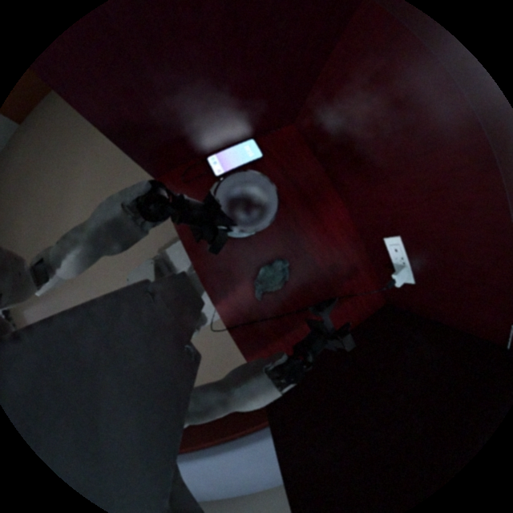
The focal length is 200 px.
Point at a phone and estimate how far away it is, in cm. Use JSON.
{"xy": [250, 152], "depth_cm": 59.7}
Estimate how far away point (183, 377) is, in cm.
24.3
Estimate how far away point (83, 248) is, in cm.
31.3
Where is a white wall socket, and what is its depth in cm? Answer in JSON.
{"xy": [401, 257], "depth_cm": 48.9}
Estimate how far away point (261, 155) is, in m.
0.60
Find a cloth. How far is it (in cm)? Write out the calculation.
Location: (270, 282)
Opposite edges: (255, 288), (287, 268)
Size in pixels = √((287 - 255)² + (288 - 268)²) = 38 px
Physical size ≈ 11.8 cm
Depth = focal length · physical size / size in pixels = 200 · 11.8 / 38 = 62.1 cm
